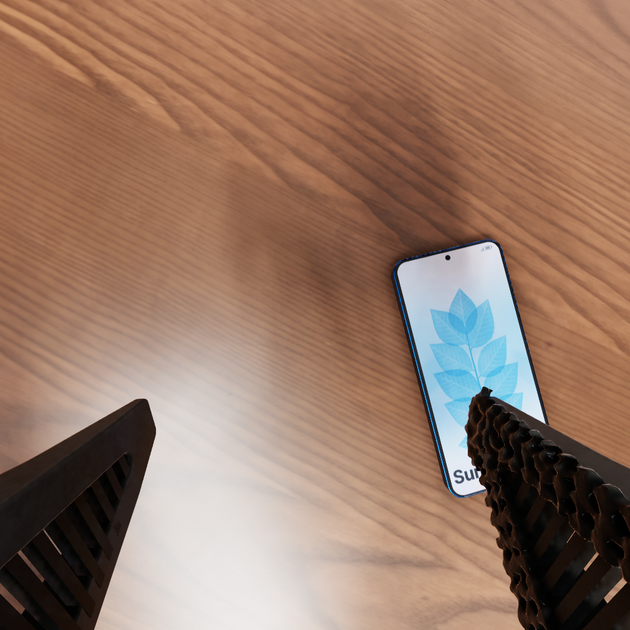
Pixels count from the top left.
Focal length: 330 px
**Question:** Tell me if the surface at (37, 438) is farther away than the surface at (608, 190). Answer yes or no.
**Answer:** No.

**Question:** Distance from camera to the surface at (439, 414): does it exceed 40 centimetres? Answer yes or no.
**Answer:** No.

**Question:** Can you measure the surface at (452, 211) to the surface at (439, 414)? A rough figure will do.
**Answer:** About 14 centimetres.

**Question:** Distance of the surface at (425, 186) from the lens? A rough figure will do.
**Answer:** About 23 centimetres.

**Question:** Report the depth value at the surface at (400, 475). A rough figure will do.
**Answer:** About 22 centimetres.

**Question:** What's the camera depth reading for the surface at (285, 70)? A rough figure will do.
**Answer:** About 22 centimetres.

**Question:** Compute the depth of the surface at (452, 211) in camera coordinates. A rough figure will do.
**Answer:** About 23 centimetres.

